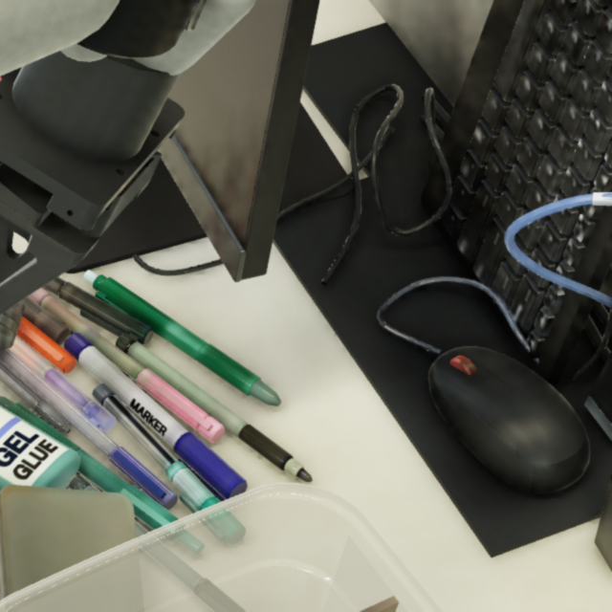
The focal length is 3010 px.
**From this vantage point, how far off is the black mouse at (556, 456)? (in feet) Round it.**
5 ft from the camera.

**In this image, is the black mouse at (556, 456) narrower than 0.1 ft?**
no

